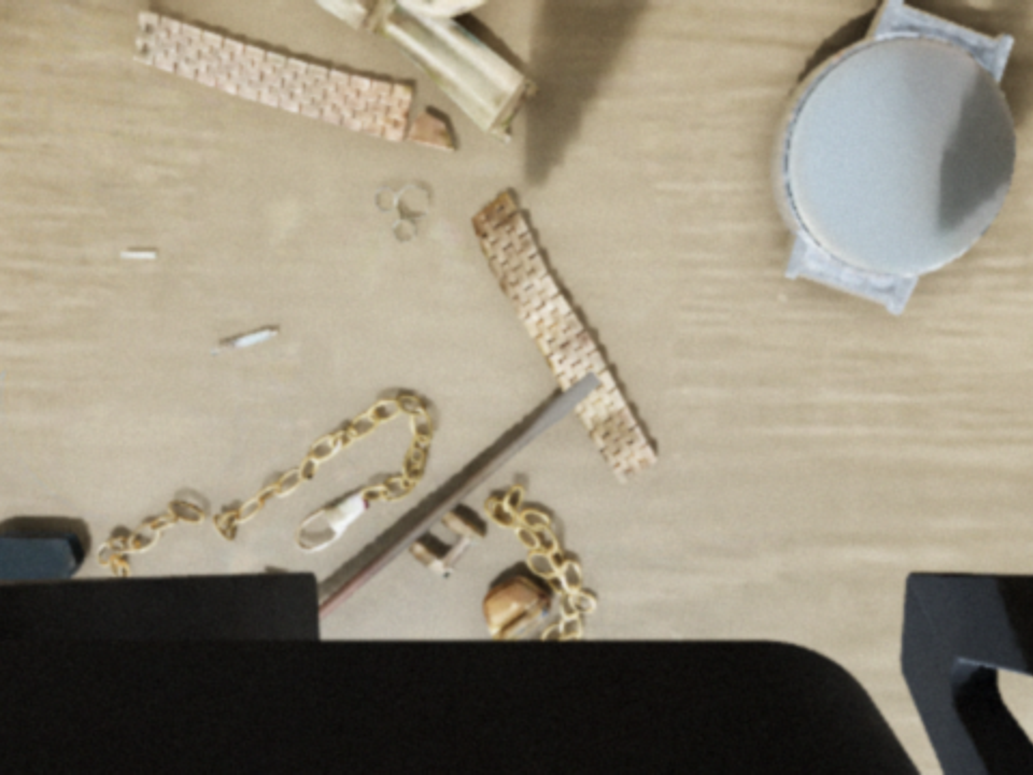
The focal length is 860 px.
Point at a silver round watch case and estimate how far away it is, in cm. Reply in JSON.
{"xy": [932, 153], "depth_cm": 16.7}
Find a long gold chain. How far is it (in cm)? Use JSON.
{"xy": [336, 513], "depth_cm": 18.8}
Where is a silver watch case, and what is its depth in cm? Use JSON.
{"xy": [892, 289], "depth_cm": 17.7}
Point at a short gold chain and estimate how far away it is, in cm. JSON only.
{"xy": [506, 506], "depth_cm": 18.8}
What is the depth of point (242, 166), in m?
0.176
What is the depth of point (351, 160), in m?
0.176
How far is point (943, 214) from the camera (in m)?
0.170
